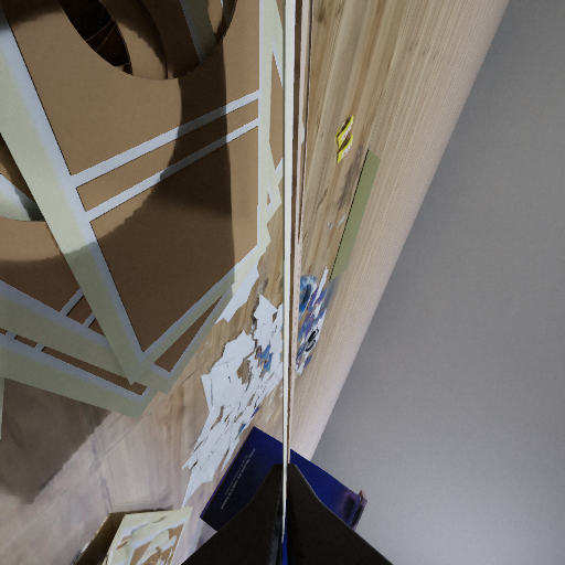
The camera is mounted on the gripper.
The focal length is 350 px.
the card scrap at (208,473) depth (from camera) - 60.9 cm
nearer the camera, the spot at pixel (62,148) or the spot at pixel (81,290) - the spot at pixel (62,148)
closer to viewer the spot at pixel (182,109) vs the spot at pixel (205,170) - the spot at pixel (182,109)
